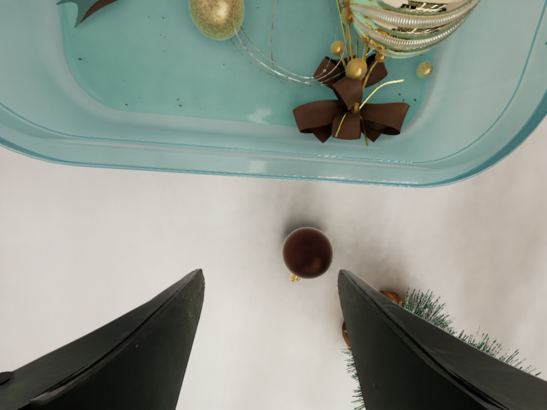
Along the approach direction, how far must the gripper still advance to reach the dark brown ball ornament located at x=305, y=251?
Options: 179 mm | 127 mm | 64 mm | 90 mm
64 mm
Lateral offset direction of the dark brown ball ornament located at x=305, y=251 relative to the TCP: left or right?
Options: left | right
right
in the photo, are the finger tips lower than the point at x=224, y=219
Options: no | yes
yes
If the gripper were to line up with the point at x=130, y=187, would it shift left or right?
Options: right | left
left
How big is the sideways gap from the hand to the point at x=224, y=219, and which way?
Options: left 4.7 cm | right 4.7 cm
left 4.7 cm
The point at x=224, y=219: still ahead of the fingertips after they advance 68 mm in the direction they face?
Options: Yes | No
Yes
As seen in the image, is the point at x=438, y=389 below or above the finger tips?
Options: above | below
below
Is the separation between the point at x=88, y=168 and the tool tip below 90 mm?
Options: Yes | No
No
